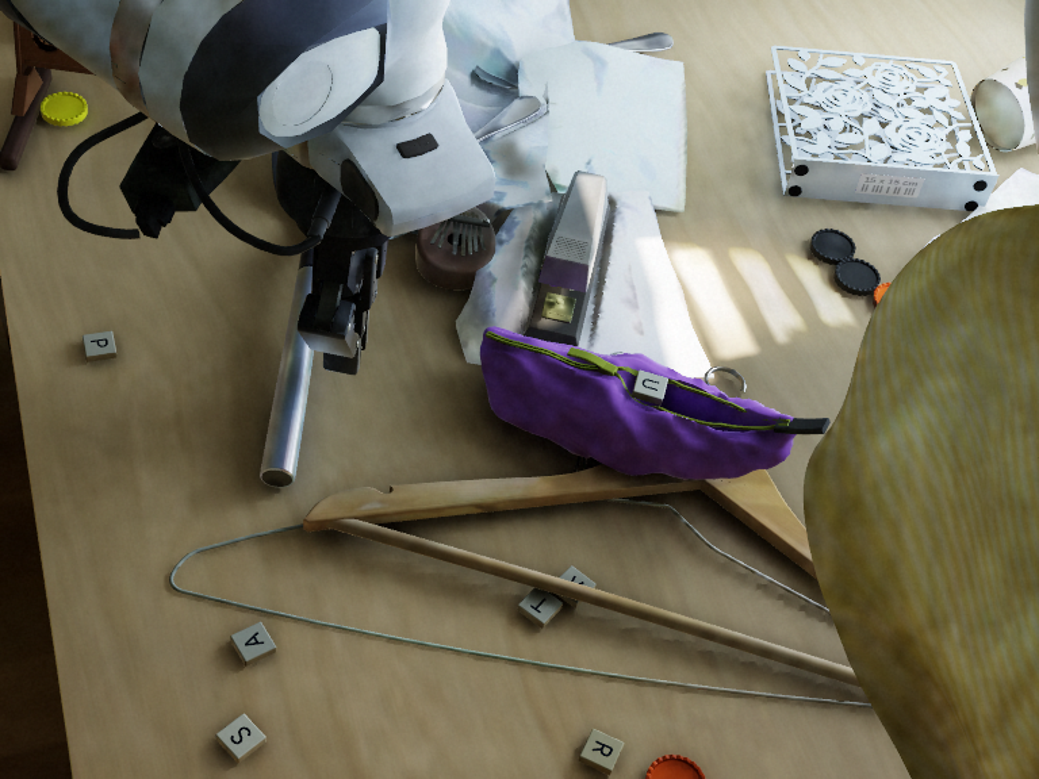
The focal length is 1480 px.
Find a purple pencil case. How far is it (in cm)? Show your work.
Pixel: (513, 371)
Opposite edges: (480, 360), (777, 463)
Size in pixels = sqrt((777 - 480)^2 + (463 - 360)^2) = 314 px
Actual size: about 19.7 cm
Distance = focal length * actual size / size in pixels = 1480 * 19.7 / 314 = 92.9 cm
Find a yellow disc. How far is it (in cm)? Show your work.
Pixel: (62, 106)
Opposite edges: (40, 109), (87, 109)
Size in pixels = 87 - 40 = 47 px
Actual size: about 3.4 cm
Distance = focal length * actual size / size in pixels = 1480 * 3.4 / 47 = 107.1 cm
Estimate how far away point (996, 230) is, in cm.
37.6
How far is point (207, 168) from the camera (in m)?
0.736
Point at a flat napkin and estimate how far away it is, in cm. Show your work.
Pixel: (604, 104)
Opposite edges: (522, 122), (686, 128)
Size in pixels = sqrt((686 - 522)^2 + (128 - 122)^2) = 164 px
Actual size: about 12.9 cm
Distance = focal length * actual size / size in pixels = 1480 * 12.9 / 164 = 116.4 cm
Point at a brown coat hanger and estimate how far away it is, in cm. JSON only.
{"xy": [602, 480], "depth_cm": 90.6}
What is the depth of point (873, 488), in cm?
44.2
